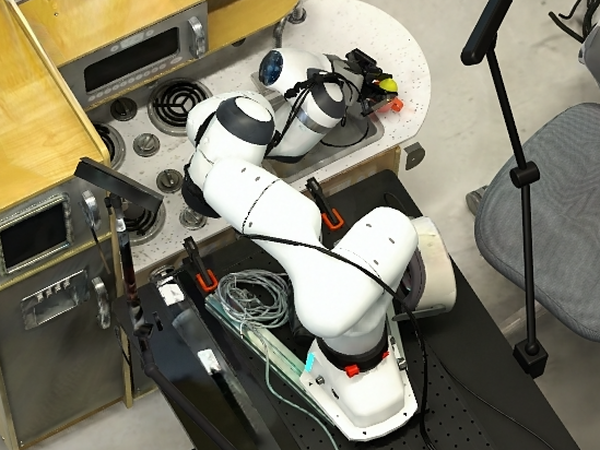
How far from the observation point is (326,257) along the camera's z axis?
3.65 meters

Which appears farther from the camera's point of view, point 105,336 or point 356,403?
point 105,336

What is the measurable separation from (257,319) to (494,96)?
1357 millimetres

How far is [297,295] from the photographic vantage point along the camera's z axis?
3.65 meters

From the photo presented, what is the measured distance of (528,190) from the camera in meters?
4.01

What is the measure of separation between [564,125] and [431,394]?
32.37 inches

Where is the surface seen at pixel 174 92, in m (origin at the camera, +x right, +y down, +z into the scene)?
(-0.249, -0.263, 4.479)

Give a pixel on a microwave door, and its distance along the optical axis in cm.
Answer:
[94, 78], 414.0 cm

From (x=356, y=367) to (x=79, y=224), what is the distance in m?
0.59

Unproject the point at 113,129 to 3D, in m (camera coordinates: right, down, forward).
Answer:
(-0.367, -0.188, 4.440)

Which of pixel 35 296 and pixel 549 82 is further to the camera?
pixel 549 82

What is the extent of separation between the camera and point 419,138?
5.12 m

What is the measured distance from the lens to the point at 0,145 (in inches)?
154.11

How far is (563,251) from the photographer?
4.45 m

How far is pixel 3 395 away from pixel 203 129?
0.85 meters

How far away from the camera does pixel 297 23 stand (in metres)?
4.58

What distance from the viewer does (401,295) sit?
4094 mm

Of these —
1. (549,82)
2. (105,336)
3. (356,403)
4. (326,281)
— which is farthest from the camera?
(549,82)

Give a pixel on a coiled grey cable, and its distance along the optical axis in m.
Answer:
(223, 296), 4.039 m
